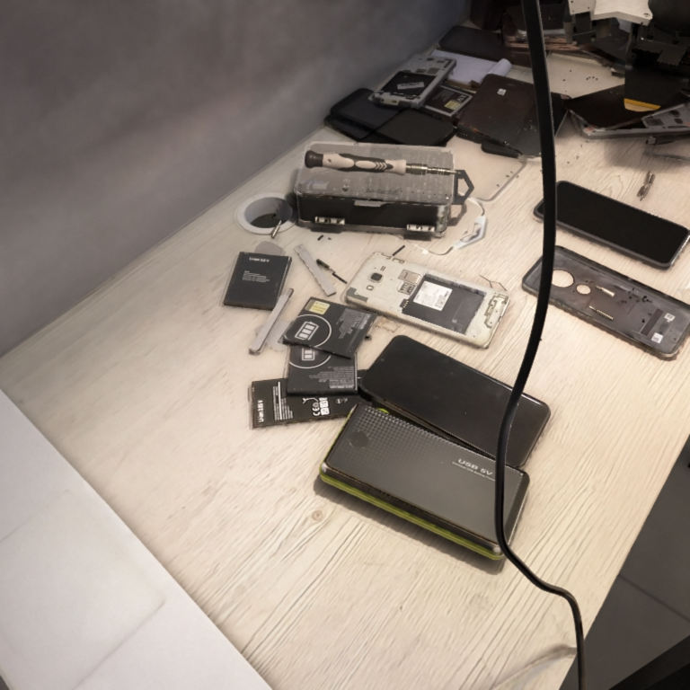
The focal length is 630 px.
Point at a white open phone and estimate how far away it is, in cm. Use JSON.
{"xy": [389, 295], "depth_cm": 61.0}
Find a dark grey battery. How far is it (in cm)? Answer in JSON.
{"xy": [328, 327], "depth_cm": 58.8}
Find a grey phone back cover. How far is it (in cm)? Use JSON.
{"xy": [673, 329], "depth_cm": 58.2}
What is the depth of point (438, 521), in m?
0.451
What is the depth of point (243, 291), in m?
0.622
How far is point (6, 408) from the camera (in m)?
0.533
